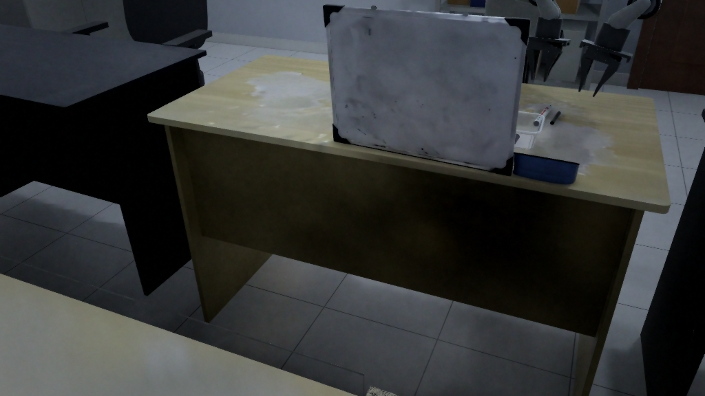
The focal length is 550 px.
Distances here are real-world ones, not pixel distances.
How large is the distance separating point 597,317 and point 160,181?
1413mm

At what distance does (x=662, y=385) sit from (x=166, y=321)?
1.481 meters

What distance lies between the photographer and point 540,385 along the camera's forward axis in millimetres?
1572

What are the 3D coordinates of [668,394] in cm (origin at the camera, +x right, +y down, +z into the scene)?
(77.8, 48.6, 134.5)

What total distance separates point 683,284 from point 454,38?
0.905m

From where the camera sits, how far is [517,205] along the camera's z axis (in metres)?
1.205

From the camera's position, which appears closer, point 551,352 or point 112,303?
point 551,352

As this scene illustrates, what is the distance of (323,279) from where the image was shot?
6.567 ft

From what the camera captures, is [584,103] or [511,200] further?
[584,103]

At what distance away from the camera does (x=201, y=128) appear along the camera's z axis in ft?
4.477

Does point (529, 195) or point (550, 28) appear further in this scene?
point (550, 28)

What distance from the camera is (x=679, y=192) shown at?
98.42 inches

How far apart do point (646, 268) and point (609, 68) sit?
3.928ft

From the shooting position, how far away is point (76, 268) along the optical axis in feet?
6.829

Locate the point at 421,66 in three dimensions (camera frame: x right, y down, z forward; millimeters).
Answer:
(134, -258, 1069)

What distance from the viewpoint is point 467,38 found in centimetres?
100.3

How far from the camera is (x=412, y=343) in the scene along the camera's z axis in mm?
1721

